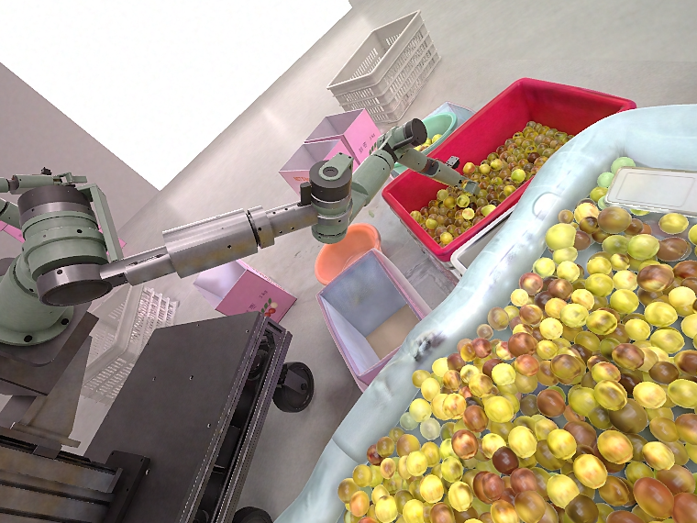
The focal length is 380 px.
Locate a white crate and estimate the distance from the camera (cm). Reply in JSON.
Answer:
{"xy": [400, 72], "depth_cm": 193.2}

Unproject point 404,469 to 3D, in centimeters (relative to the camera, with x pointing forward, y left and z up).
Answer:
(55.9, -8.4, -30.9)

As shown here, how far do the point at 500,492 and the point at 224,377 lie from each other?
0.647 m

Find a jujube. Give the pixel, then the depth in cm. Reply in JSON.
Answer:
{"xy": [558, 446], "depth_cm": 45.6}

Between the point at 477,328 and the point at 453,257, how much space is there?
0.241m

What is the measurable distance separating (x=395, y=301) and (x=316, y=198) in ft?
2.185

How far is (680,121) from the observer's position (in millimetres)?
595

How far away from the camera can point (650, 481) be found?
39.3 centimetres

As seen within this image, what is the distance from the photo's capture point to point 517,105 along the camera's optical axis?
1109 millimetres

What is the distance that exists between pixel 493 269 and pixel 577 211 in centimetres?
17.5

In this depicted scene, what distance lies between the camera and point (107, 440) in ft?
3.357

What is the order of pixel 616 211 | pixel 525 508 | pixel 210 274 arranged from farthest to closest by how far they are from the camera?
pixel 210 274
pixel 616 211
pixel 525 508

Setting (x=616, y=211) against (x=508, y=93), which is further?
(x=508, y=93)

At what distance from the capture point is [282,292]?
4.947 feet

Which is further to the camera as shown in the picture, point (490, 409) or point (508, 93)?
point (508, 93)

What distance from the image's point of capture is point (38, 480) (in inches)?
29.09

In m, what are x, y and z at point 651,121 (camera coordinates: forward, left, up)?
(0.627, -0.506, 0.234)

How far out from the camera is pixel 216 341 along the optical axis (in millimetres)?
1006

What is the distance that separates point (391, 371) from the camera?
2.150ft
